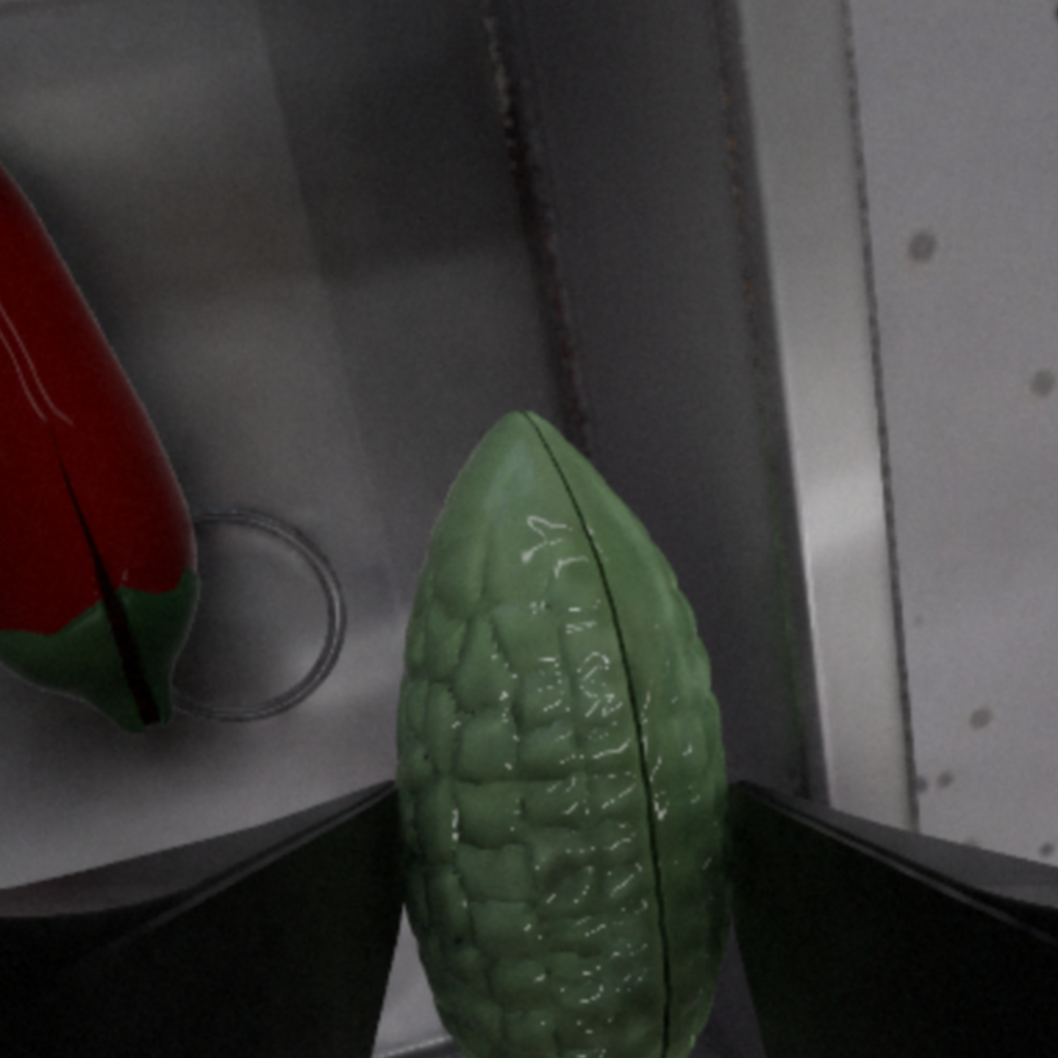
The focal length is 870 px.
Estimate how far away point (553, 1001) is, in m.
0.097
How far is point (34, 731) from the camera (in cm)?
15.7
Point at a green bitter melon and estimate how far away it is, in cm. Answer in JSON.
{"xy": [545, 740], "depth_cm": 9.1}
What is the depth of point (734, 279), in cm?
9.4
